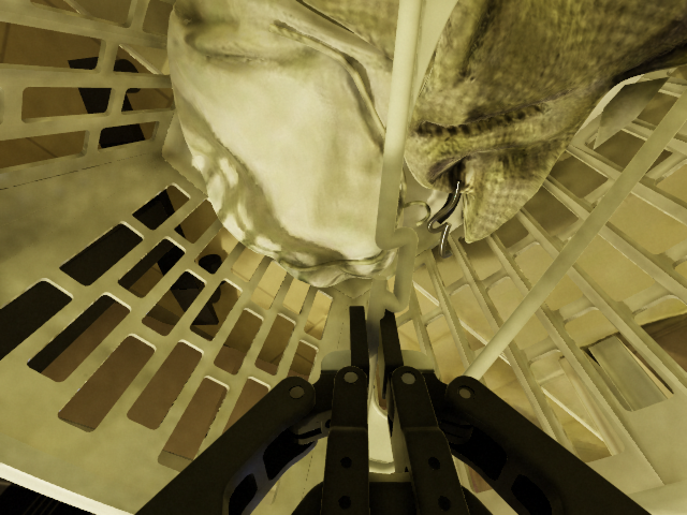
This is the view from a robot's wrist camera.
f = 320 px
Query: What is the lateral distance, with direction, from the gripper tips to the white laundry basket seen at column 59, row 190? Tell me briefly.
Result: From here, 22.7 cm to the left.
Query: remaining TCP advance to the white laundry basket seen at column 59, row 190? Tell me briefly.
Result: 11.5 cm ahead.
